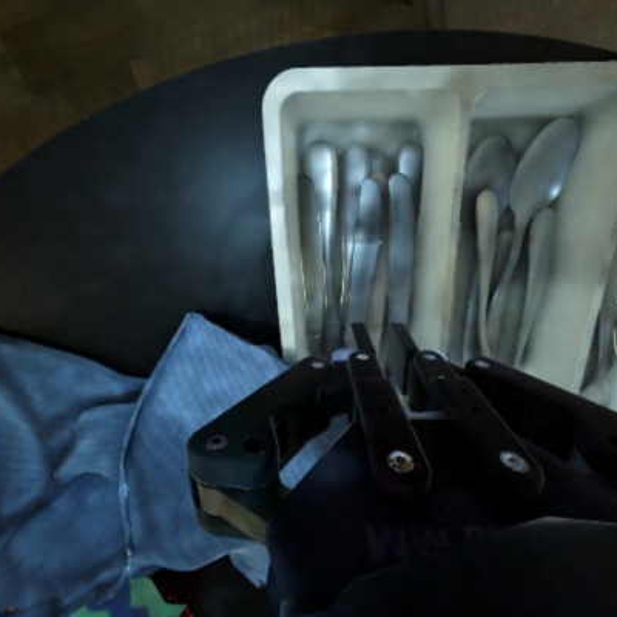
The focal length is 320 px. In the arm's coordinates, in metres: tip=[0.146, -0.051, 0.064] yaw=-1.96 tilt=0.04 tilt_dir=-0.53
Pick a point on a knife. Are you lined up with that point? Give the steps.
Knife: at (374, 330)
Going straight down, the gripper lands at: (362, 312)
Error right in the picture ≈ 0.009 m
Error up in the picture ≈ -0.015 m
Picture right, in the arm's axes = (cos(yaw), sin(yaw)) = (cos(-1.96), sin(-1.96)) = (-0.379, -0.925)
Picture up, in the arm's axes = (-sin(yaw), cos(yaw)) = (0.925, -0.379)
Move = error right × picture right + error up × picture up = 0.009 × (-0.379, -0.925) + (-0.015) × (0.925, -0.379) = (-0.017, -0.003) m
Goal = tip + move = (0.146, -0.051) + (-0.017, -0.003) = (0.129, -0.054) m
Length of the move = √((-0.017)² + (-0.003)²) = 0.017 m
Lined up (within 0.02 m)? 0.017 < 0.02, so yes
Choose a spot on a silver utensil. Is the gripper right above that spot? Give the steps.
Silver utensil: at (543, 235)
Going straight down, the gripper lands at: (362, 312)
Error right in the picture ≈ 0.118 m
Error up in the picture ≈ 0.054 m
Picture right, in the arm's axes = (cos(yaw), sin(yaw)) = (cos(-1.96), sin(-1.96)) = (-0.379, -0.925)
Picture up, in the arm's axes = (-sin(yaw), cos(yaw)) = (0.925, -0.379)
Move = error right × picture right + error up × picture up = 0.118 × (-0.379, -0.925) + 0.054 × (0.925, -0.379) = (0.005, -0.130) m
Goal = tip + move = (0.146, -0.051) + (0.005, -0.130) = (0.151, -0.181) m
Length of the move = √(0.005² + (-0.130)²) = 0.130 m
Lined up (within 0.02 m)? 0.130 ≥ 0.02, so no
